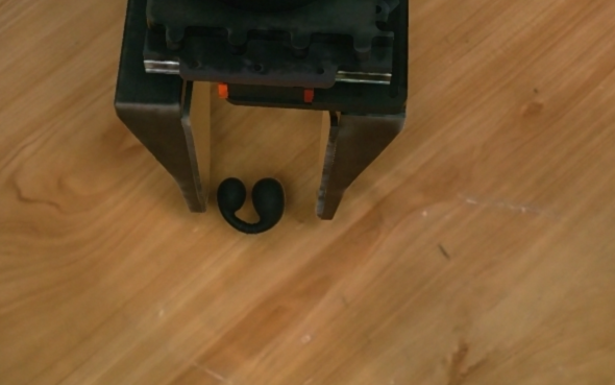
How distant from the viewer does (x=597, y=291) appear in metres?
0.457

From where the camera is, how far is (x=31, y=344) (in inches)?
17.50

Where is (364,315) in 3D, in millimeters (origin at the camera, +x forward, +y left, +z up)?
(452, -22, -48)

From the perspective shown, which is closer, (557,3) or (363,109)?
(363,109)

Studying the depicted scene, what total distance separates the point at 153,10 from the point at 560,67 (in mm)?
191

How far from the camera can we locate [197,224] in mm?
460

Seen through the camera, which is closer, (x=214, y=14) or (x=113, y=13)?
(x=214, y=14)

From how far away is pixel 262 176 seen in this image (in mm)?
467

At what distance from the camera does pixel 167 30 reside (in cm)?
36.9

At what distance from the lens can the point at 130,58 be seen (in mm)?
394

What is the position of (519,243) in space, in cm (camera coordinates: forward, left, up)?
(46.2, -8.4, -2.0)

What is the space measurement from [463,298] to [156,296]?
120 millimetres

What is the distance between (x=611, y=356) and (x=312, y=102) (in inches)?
6.51

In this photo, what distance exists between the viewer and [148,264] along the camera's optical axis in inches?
17.91

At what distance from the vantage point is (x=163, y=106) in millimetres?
385

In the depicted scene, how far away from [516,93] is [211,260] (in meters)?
0.144

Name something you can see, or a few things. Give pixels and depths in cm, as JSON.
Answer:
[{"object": "black wireless earbud", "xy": [268, 208], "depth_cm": 44.8}]

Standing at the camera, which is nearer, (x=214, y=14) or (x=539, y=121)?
(x=214, y=14)
